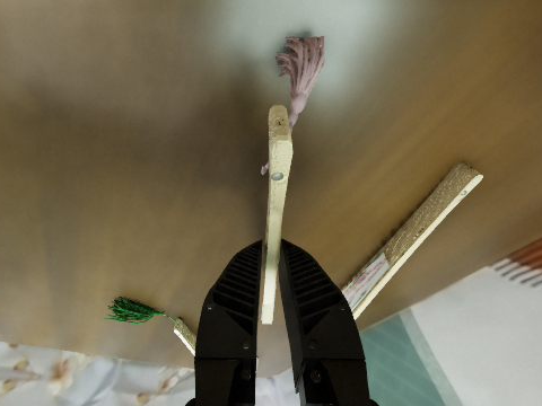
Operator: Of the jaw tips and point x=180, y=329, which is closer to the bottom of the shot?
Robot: point x=180, y=329
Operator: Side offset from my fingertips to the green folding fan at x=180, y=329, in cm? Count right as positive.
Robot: -11.7
